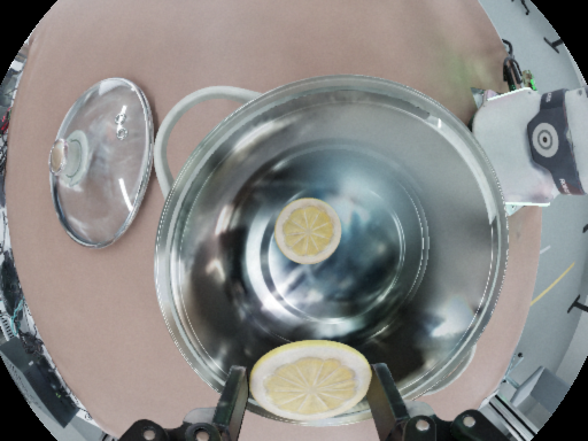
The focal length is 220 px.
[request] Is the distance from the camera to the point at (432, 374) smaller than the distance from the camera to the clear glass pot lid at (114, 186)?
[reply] Yes
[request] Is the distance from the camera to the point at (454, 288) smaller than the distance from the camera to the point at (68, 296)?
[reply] Yes
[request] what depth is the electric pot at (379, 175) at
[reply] 7.6 inches
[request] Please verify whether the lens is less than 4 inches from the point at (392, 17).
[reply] No
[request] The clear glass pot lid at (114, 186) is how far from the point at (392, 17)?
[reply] 17.0 inches
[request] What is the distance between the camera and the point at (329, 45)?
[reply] 8.3 inches
